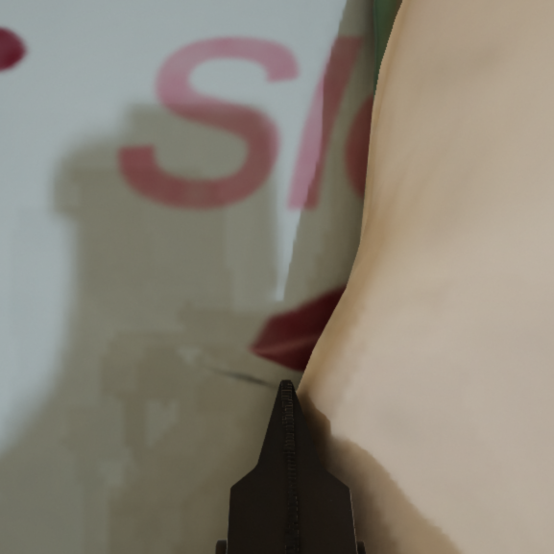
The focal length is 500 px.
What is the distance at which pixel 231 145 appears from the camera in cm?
17.7

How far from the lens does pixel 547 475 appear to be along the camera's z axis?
3.35 inches

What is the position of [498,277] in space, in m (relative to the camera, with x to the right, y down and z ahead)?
(0.040, 0.000, 0.090)

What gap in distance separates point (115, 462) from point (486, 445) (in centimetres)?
11.7

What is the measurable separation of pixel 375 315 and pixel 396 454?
0.099 feet

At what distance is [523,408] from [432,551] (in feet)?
0.118

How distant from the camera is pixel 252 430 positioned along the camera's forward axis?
0.161 metres

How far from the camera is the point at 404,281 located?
10.4 centimetres

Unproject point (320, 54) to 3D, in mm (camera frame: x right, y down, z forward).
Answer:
(16, -82, 183)

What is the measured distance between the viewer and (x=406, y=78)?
12.0 centimetres

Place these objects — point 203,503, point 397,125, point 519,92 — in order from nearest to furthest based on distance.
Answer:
point 519,92
point 397,125
point 203,503

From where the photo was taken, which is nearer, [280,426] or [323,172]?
[280,426]

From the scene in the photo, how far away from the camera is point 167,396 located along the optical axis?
6.42 inches

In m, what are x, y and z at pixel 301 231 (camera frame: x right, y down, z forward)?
(0.009, -0.016, 0.172)

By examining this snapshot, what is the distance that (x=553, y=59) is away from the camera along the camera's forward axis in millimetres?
96

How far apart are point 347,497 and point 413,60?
0.100m

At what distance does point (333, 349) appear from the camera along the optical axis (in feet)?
0.394

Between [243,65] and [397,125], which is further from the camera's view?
[243,65]

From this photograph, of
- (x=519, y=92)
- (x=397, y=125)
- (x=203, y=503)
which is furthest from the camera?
(x=203, y=503)

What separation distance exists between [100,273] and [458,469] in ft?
0.414

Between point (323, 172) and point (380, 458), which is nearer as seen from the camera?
point (380, 458)

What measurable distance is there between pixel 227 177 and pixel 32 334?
8.5 cm

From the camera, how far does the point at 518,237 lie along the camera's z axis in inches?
3.54
